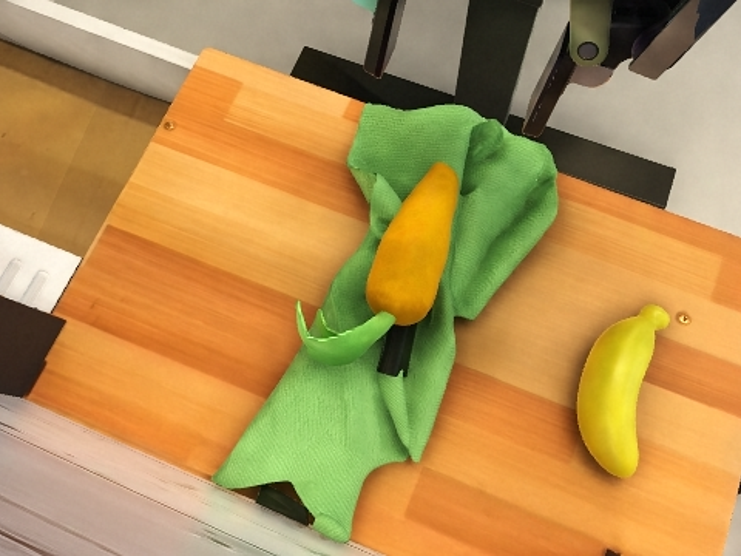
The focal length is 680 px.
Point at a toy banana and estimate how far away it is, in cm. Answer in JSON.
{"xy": [624, 351], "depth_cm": 35.8}
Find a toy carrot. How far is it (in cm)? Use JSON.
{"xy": [417, 264], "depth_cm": 34.8}
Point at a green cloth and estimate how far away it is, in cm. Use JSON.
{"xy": [511, 206], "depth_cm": 40.5}
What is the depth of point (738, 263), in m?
0.408
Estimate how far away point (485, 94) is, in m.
0.936
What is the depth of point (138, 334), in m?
0.393
